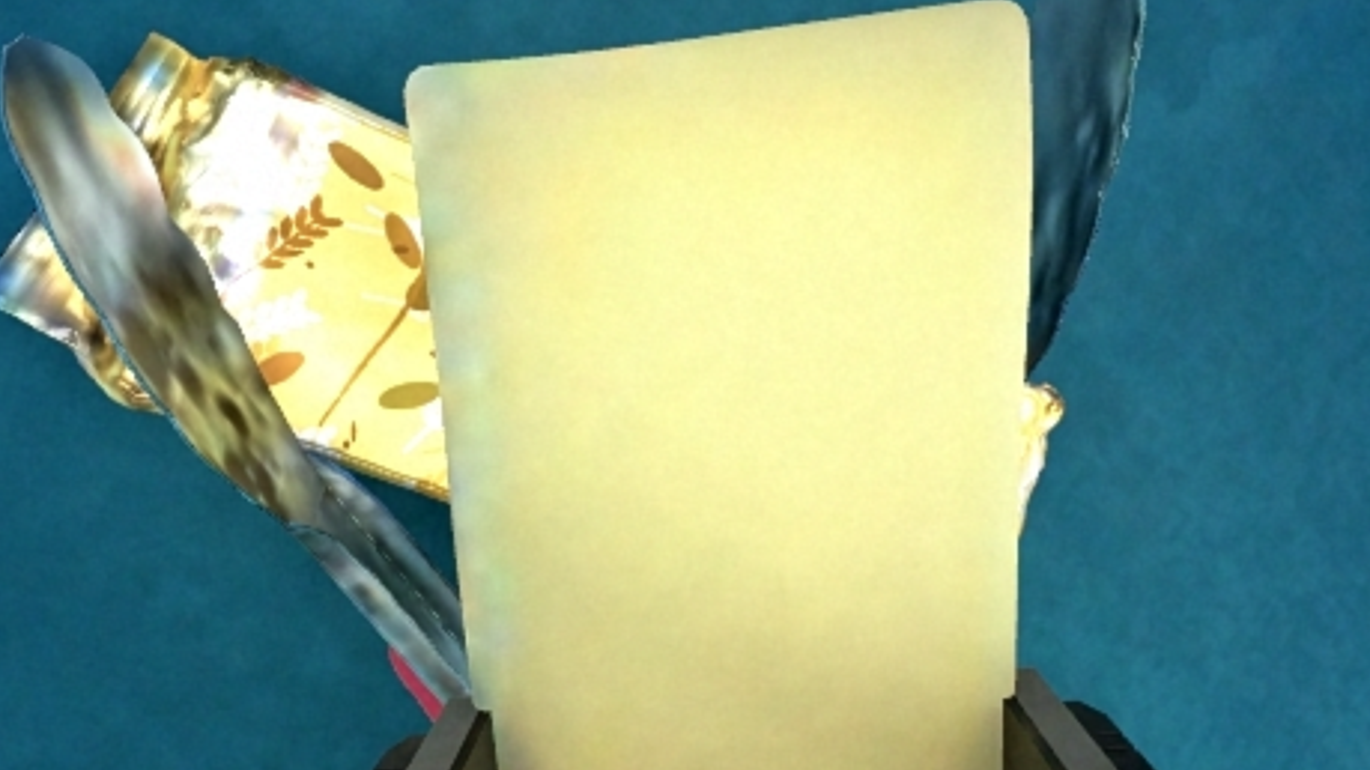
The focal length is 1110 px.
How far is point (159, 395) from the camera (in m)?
0.141
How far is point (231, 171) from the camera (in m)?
0.168
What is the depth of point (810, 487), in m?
0.130
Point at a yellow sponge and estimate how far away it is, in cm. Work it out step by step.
Position in the image: (777, 538)
Edge pixels: (447, 488), (1020, 423)
Size in the image = √((1020 − 447)² + (488 − 423)²) = 577 px
Actual size ≈ 6.8 cm
Distance = focal length × actual size ÷ size in the image = 1110 × 6.8 ÷ 577 = 13.1 cm
